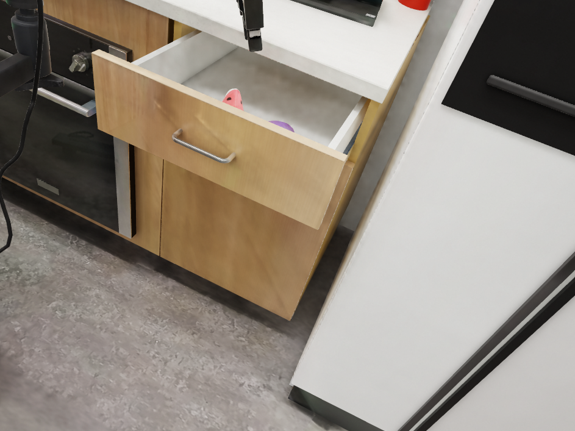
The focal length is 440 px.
- Which is the far one, the spot at (563, 126) or the spot at (520, 305)?
- the spot at (520, 305)
- Tell me how far into the scene the spot at (503, 131) sits, measured from the camera.
- 59.2 centimetres
- what depth is the spot at (427, 58) at
- 132.2 centimetres
- depth of the spot at (47, 109)
- 113.6 centimetres
- depth from camera for the spot at (272, 149)
- 68.8 centimetres
- For this image, determine the depth of the spot at (444, 408).
- 95.4 centimetres
